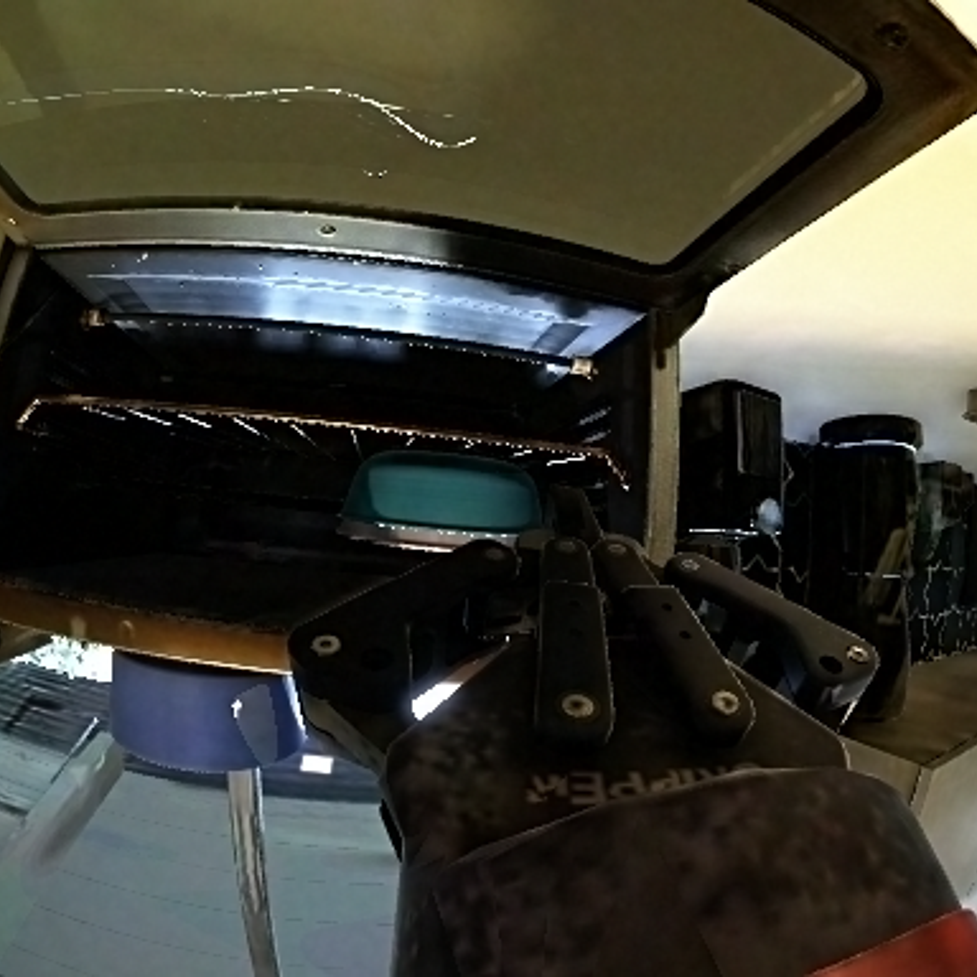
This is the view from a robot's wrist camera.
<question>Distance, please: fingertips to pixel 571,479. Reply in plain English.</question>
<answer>From the fingertips, the distance to pixel 571,479 comes to 163mm.</answer>
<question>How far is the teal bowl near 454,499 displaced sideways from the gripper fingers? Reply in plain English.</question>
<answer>To line the gripper up with the teal bowl near 454,499, it needs to move 40mm to the left.</answer>
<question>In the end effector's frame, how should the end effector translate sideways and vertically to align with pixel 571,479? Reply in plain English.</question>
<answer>In the end effector's frame, pointing the fingers straight at pixel 571,479 calls for a shift of 30mm to the right and 52mm down.</answer>
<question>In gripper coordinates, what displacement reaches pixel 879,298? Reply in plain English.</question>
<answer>In the gripper's own frame, the offset from the fingertips to pixel 879,298 is 270mm to the right, 88mm up and 174mm forward.</answer>
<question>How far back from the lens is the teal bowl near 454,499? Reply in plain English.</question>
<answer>The depth of the teal bowl near 454,499 is 239mm.</answer>
